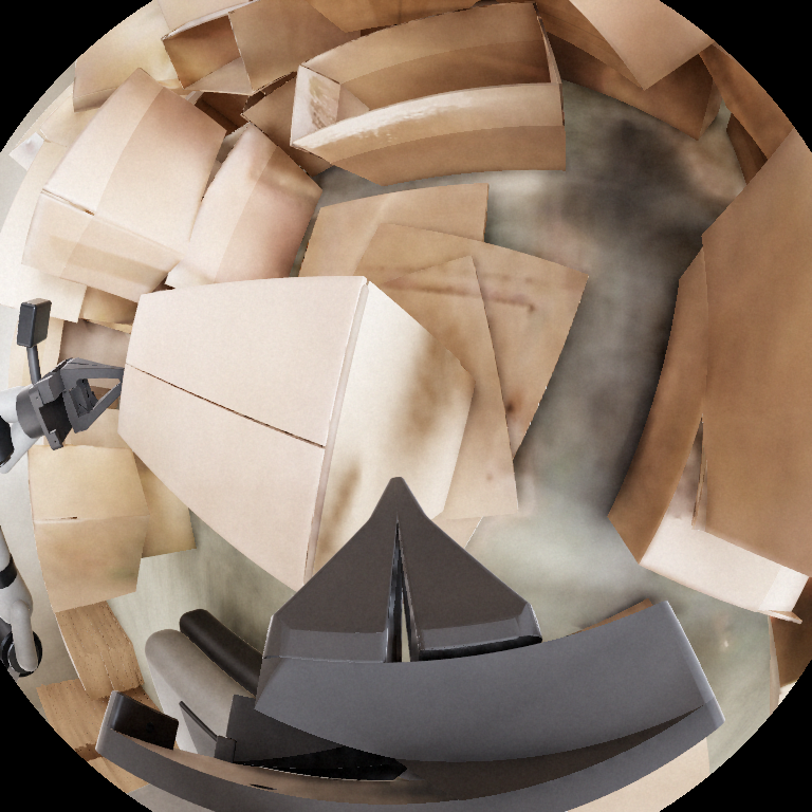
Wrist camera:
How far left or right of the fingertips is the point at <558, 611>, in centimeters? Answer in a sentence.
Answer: The off-center distance of the point at <558, 611> from the gripper centerline is 16.0 cm to the right.
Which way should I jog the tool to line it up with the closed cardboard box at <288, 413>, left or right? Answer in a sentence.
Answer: Measured against the claw, the closed cardboard box at <288, 413> lies left.
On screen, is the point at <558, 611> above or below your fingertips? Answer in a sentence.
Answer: The point at <558, 611> appears below the fingertips in the camera image.
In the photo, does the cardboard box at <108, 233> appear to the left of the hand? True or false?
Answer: true
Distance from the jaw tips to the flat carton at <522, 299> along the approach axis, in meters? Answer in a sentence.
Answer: The along-axis distance from the fingertips to the flat carton at <522, 299> works out to 0.205 m.
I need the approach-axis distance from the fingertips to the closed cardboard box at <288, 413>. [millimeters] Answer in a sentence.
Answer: The along-axis distance from the fingertips to the closed cardboard box at <288, 413> works out to 20 mm.
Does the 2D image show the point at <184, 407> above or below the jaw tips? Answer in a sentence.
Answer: In the 2D image, the point at <184, 407> is above the jaw tips.
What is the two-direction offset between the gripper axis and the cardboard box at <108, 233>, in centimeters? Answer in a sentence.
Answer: To center the cardboard box at <108, 233> on the tool axis, the gripper moves 28.0 cm to the left and 14.0 cm up.
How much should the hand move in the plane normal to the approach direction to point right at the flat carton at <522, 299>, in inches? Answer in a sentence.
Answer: Aligning the claw with the flat carton at <522, 299> in gripper coordinates takes 4.8 in to the right and 1.4 in up.
